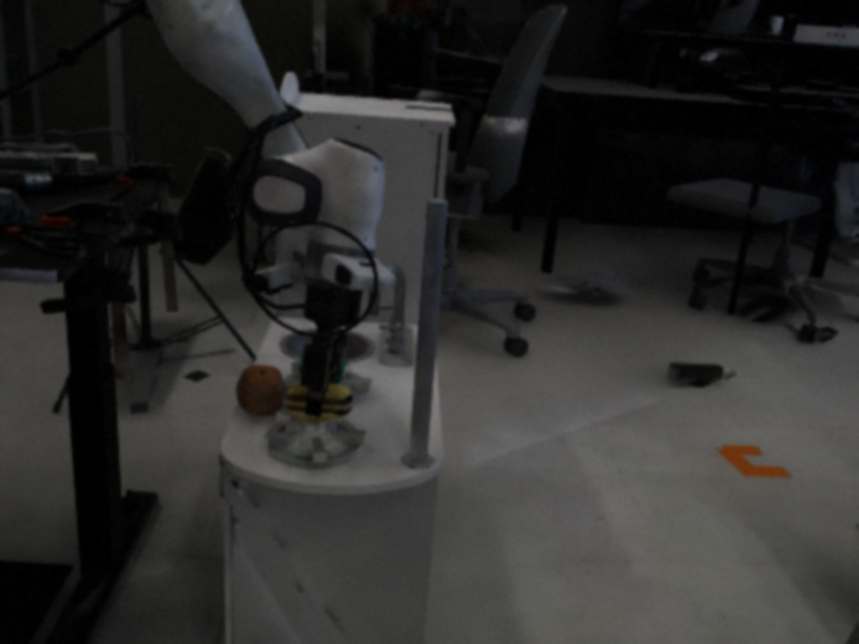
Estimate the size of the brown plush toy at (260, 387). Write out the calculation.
True span ≈ 7.4 cm
Edge pixels: (260, 365), (260, 415)
Span in pixels = 415 - 365 = 50 px
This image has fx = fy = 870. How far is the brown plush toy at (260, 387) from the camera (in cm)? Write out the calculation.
Depth = focal length × true span / span in pixels = 870 × 7.4 / 50 = 128.8 cm
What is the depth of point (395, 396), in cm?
135.0
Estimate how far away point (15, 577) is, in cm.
150.3
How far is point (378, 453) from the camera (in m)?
1.180
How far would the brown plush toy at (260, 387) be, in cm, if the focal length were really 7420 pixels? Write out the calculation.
Depth = focal length × true span / span in pixels = 7420 × 7.4 / 50 = 1098.2 cm
